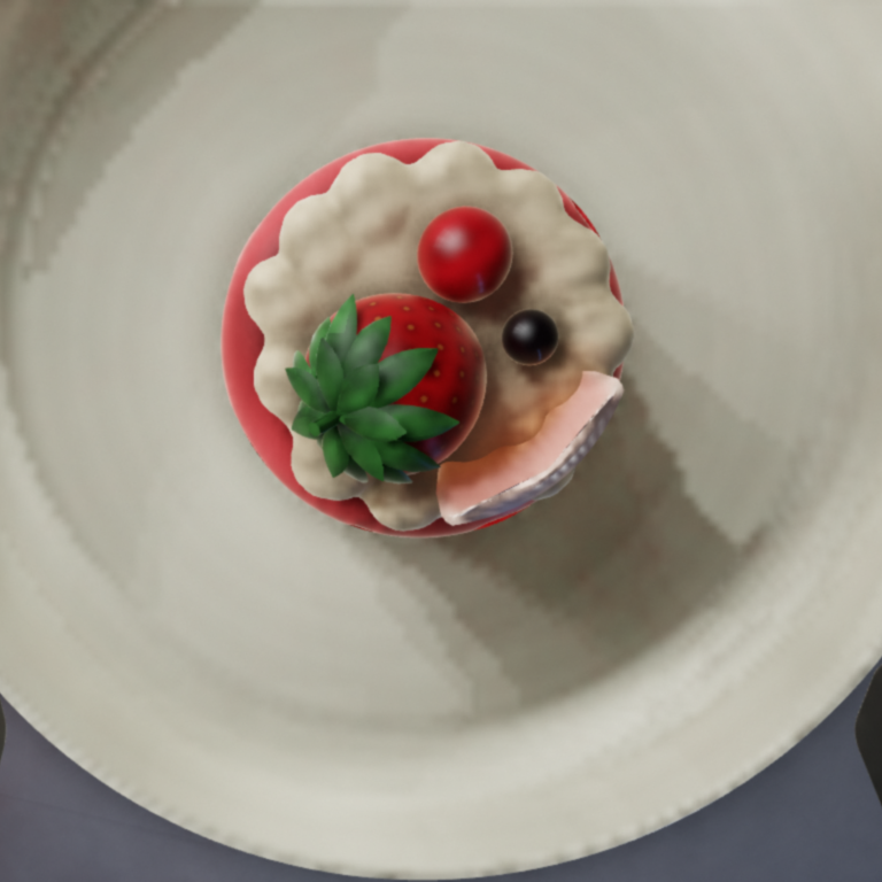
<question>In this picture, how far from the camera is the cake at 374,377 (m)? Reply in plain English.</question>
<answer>The cake at 374,377 lies at roughly 0.104 meters from the camera.</answer>
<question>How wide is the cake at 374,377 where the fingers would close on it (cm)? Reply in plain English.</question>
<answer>The real-world width of the cake at 374,377 is close to 6.2 centimeters.</answer>
